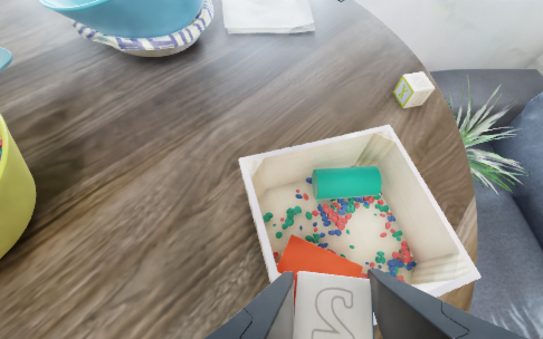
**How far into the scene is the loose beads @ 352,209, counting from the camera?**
22.1 centimeters

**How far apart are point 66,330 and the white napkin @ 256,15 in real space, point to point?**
40.3 centimeters

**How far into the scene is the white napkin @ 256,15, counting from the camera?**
37.0 centimeters

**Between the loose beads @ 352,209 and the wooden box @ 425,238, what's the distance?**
6.5 centimeters

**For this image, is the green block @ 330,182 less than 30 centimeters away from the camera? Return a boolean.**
true

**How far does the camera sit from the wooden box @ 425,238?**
18.2 centimeters

